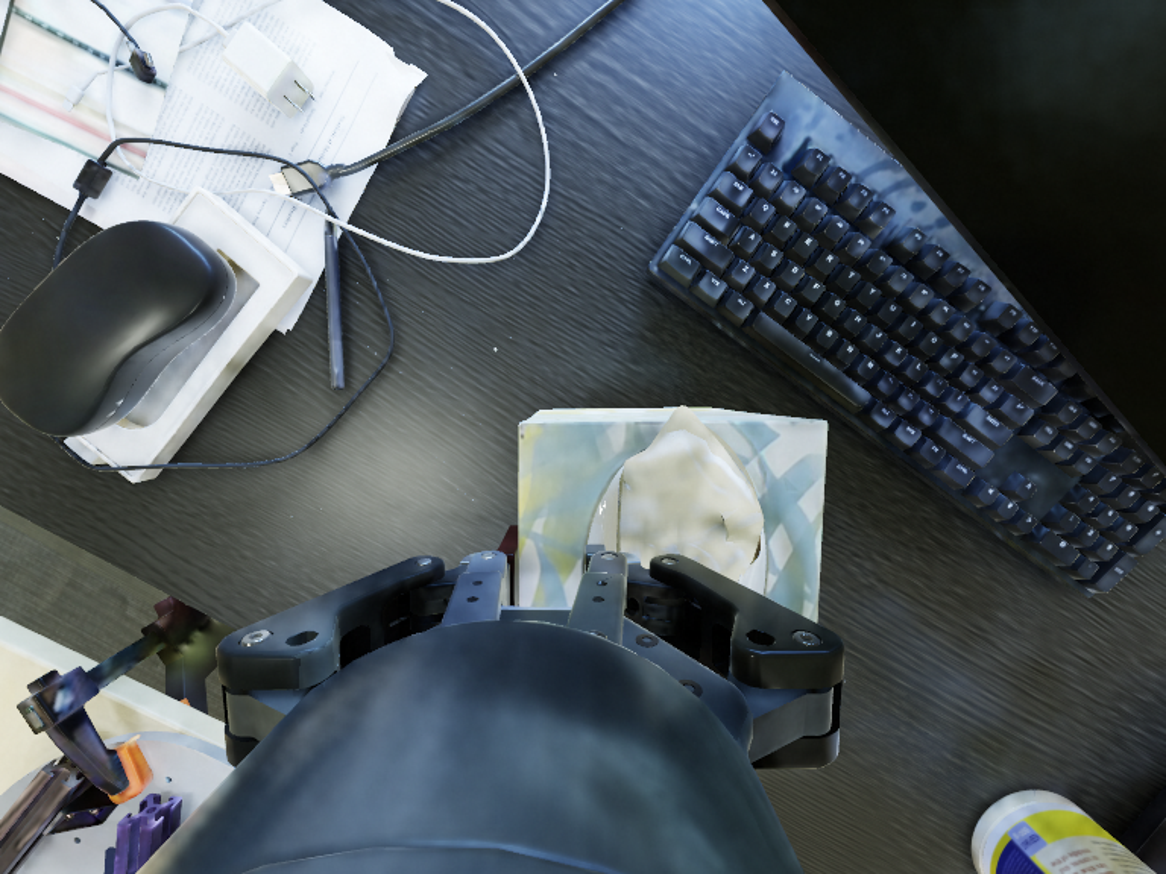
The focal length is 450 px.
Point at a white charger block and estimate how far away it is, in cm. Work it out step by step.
Position in the image: (258, 56)
Edges: (258, 90), (287, 56)
Size in the image = √((287 − 258)² + (90 − 56)²) = 45 px
Physical size ≈ 3.0 cm
Depth = focal length × physical size / size in the image = 450 × 3.0 / 45 = 30.0 cm
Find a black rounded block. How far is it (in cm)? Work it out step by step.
Position in the image: (75, 377)
Edges: (17, 417), (195, 235)
Size in the image = √((195 − 17)² + (417 − 235)²) = 255 px
Physical size ≈ 16.8 cm
Depth = focal length × physical size / size in the image = 450 × 16.8 / 255 = 29.6 cm
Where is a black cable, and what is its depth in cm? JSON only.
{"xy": [319, 170], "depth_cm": 32.1}
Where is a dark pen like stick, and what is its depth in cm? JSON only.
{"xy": [333, 293], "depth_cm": 33.4}
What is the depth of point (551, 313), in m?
0.347
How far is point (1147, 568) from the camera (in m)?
0.376
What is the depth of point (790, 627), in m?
0.101
